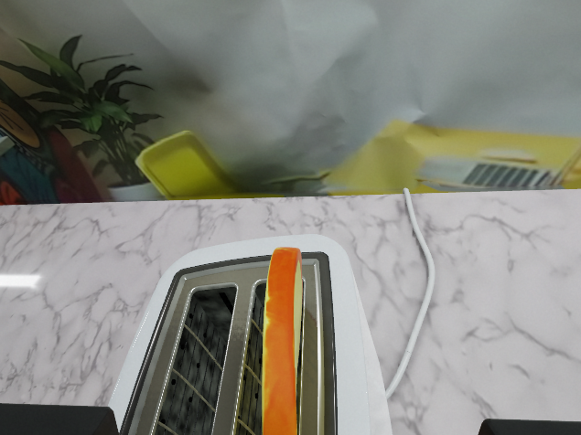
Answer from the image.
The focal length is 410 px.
point 201,332 distance to camera:
28 cm
camera-to-point 145,373 distance:
22 cm
the toast slice at pixel 281,421 depth estimate:
13 cm
nearer the camera, point 379,289 or the white power cord at pixel 407,352:
the white power cord at pixel 407,352
